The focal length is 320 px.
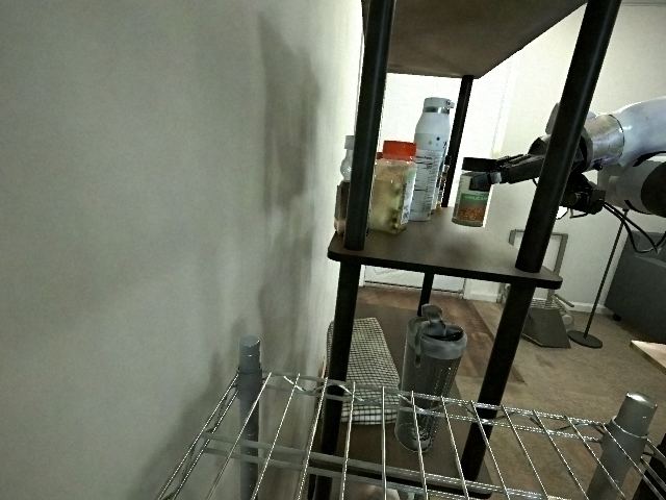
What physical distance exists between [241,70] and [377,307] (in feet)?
2.727

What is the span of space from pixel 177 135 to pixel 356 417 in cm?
54.6

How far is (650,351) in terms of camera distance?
961mm

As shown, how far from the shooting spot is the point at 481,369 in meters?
2.002

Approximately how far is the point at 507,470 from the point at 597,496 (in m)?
1.286

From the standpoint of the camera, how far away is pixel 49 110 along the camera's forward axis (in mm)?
156

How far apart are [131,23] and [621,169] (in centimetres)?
69.5

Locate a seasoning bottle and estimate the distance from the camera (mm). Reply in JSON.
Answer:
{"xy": [386, 209], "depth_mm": 536}

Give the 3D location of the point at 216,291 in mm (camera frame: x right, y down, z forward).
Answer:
(-127, 45, 355)

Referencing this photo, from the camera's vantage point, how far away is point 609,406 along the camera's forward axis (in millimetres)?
1737

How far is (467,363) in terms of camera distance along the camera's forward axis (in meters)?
2.057

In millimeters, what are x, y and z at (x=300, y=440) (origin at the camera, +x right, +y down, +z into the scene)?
(-110, 639, 1093)

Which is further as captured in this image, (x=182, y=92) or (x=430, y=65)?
(x=430, y=65)

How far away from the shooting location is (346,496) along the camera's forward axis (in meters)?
0.715

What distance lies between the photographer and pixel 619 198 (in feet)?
1.813

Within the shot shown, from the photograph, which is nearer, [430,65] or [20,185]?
[20,185]

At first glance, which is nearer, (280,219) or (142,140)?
(142,140)

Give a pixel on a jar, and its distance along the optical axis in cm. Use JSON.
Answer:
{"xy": [468, 198], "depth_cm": 56.3}

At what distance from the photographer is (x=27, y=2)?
0.465 ft
